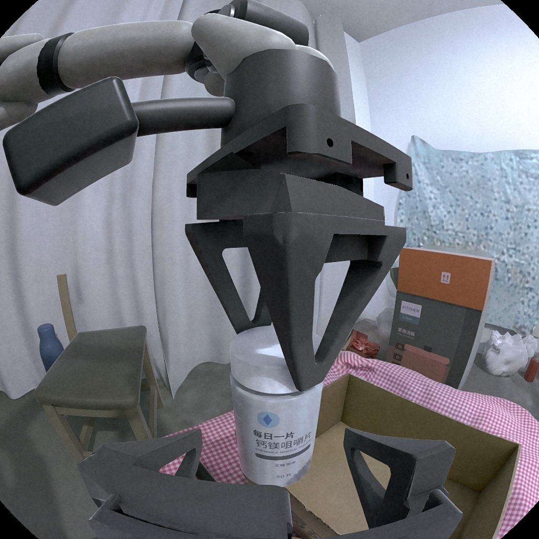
The Euclidean distance from the gripper fingertips to point (339,394) is 0.259 m.
Measured sideways from the fingers, the position of point (399,373) is 0.279 m to the right.
The forward distance from the fingertips along the tool axis to point (399,373) is 0.331 m.
Relative to the jaws, the side-to-side position of point (318,523) is 0.039 m to the right.
Ignoring sideways offset, point (318,523) is ahead of the fingertips along the gripper's pointing direction by 0.008 m.
